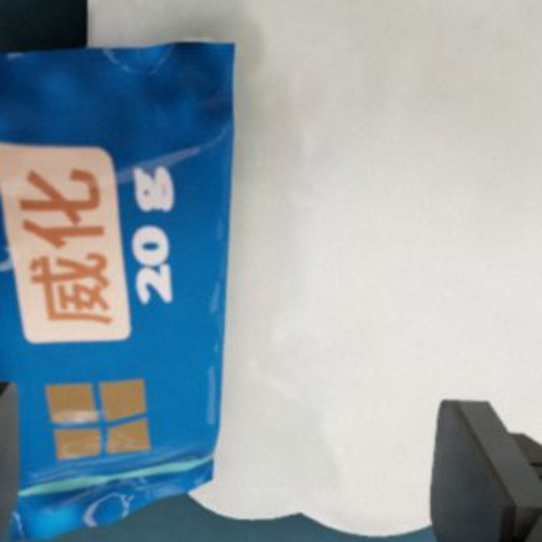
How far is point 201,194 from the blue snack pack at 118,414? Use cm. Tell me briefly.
The estimated distance from the blue snack pack at 118,414 to point 201,194 is 5 centimeters.

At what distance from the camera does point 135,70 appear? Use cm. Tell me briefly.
From where the picture was taken, point 135,70 is about 18 centimeters away.

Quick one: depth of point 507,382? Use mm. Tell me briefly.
The camera is separated from point 507,382 by 231 millimeters.

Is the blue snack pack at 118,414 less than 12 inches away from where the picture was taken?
yep

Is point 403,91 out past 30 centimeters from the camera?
nope

